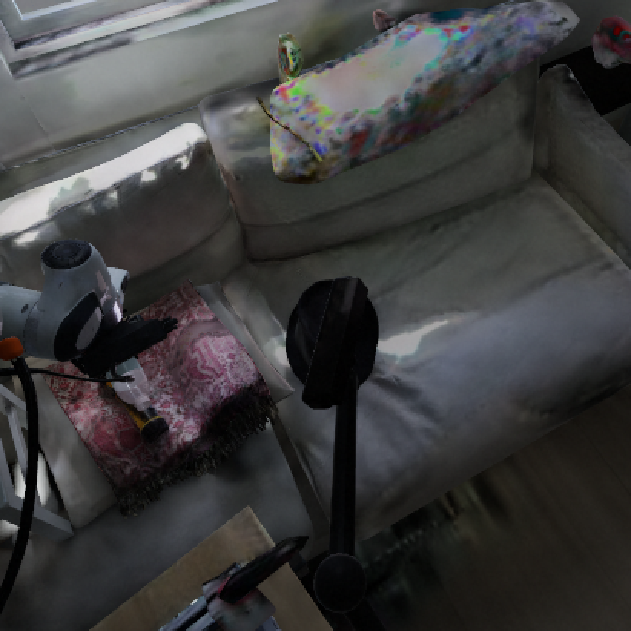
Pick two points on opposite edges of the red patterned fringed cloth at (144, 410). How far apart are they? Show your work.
Physical span ≈ 35.5 cm
Edge pixels: (87, 448), (242, 347)
Apparent span = √((242 − 87)² + (448 − 347)²) = 185 px
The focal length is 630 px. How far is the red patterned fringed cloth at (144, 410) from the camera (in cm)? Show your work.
Depth = focal length × physical span / apparent span = 630 × 35.5 / 185 = 120.9 cm
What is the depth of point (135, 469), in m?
1.238
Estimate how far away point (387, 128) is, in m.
1.311
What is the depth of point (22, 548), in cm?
57.1
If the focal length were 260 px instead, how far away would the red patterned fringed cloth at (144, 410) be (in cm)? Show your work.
Depth = focal length × physical span / apparent span = 260 × 35.5 / 185 = 49.9 cm
